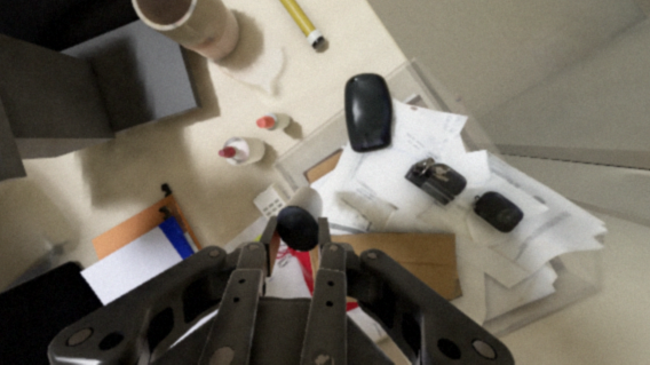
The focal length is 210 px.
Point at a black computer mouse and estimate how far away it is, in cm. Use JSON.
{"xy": [370, 93], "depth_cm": 27.4}
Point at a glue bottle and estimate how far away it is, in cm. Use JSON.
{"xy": [255, 150], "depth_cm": 33.0}
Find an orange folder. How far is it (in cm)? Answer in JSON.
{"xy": [137, 225], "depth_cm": 41.6}
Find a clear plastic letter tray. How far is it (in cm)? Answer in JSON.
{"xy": [414, 80], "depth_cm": 29.8}
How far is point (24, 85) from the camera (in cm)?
26.8
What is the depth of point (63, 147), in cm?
33.2
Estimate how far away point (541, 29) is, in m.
0.929
